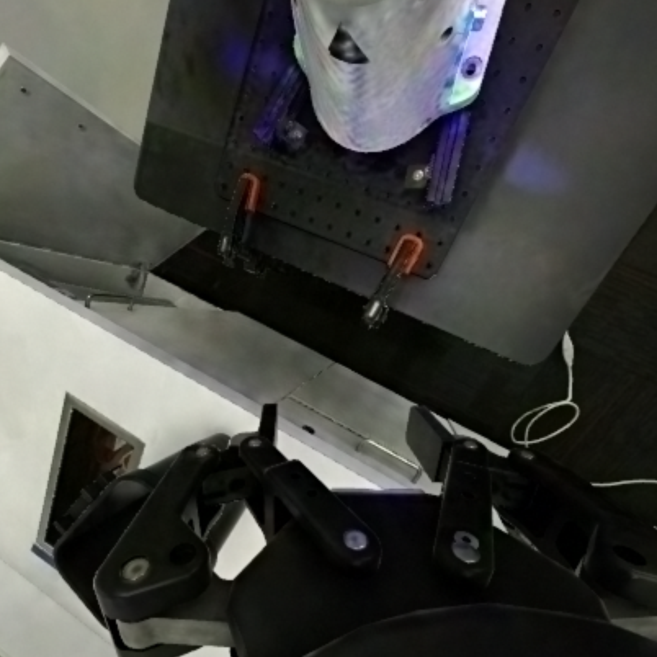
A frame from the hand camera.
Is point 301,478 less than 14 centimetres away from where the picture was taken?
yes
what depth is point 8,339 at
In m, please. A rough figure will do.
approximately 0.47 metres
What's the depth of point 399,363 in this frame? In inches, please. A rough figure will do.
approximately 47 inches
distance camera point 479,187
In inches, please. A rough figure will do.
approximately 16 inches
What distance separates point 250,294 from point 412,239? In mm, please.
approximately 999 millimetres
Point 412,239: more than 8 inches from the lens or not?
yes
